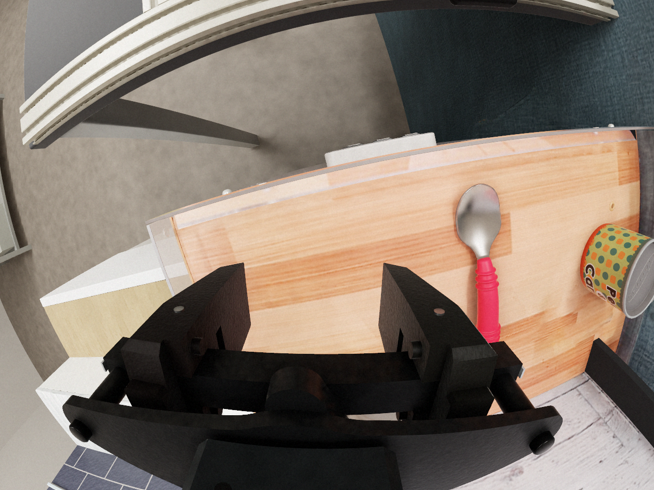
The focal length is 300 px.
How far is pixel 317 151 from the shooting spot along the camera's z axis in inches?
40.25

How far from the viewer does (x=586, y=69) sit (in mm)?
196

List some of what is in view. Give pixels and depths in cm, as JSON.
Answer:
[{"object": "can", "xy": [626, 269], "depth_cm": 14.1}, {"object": "spoon", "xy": [482, 230], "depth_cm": 18.7}]

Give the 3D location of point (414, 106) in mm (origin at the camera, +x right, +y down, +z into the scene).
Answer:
(277, -439, 844)

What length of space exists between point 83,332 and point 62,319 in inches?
2.29

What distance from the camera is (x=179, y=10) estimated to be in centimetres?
13.6

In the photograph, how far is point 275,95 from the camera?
96.3 centimetres

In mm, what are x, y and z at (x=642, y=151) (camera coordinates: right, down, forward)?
(305, -90, 159)

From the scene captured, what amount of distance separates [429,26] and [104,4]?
2.119 feet

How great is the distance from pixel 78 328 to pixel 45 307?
10.0cm

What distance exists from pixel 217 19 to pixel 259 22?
1.11 inches

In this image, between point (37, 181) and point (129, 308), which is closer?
point (129, 308)

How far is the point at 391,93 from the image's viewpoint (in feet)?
3.141

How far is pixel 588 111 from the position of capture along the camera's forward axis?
0.220 metres

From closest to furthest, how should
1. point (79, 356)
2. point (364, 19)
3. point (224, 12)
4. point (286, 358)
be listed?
point (286, 358)
point (224, 12)
point (79, 356)
point (364, 19)

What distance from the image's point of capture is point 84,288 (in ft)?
1.169

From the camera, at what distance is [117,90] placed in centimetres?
17.4

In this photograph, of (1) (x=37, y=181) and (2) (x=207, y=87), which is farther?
(1) (x=37, y=181)
